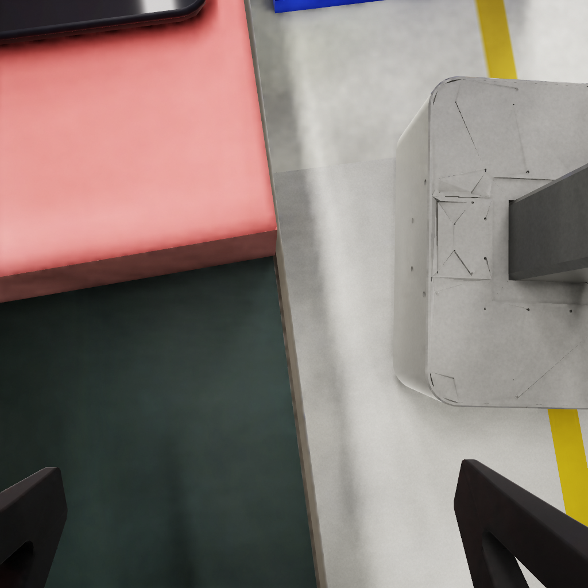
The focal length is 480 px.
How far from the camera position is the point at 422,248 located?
73.9 centimetres

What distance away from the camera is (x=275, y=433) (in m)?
0.186

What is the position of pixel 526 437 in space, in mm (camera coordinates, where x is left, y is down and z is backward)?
(-460, 284, -958)

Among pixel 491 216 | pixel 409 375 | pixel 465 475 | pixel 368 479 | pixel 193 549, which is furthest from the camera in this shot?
pixel 368 479

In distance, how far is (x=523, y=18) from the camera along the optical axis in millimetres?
1013

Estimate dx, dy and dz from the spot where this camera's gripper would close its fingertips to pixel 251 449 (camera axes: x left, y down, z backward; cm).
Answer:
(0.9, 1.6, -7.5)

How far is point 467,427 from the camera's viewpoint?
95.3cm

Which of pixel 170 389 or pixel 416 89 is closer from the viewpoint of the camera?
pixel 170 389

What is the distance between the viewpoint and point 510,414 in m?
0.959

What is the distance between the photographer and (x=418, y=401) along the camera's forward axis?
37.46 inches

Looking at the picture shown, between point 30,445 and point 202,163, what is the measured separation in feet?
0.416

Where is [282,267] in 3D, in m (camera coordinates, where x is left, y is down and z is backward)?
(0.004, -0.011, -0.191)

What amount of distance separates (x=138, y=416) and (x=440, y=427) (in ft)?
2.851

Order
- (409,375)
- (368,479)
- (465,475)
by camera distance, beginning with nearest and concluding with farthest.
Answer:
(465,475) → (409,375) → (368,479)

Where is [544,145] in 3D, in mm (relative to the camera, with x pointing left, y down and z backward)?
(-382, -226, -738)

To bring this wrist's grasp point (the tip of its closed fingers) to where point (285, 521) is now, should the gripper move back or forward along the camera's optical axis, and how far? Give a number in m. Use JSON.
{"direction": "forward", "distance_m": 0.074}

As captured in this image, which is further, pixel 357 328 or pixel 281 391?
pixel 357 328

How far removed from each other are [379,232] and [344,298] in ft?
0.493

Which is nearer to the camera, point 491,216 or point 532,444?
point 491,216

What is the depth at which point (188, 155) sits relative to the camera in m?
0.134

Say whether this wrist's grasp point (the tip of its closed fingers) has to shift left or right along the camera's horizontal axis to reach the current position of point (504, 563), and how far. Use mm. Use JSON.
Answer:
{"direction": "right", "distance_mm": 48}

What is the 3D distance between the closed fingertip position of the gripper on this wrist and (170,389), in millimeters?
85

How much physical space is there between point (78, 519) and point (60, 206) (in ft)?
0.392

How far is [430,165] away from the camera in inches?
28.63

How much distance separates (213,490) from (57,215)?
4.48 inches

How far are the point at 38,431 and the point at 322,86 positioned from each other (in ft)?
3.089

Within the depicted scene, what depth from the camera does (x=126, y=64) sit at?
0.135 m
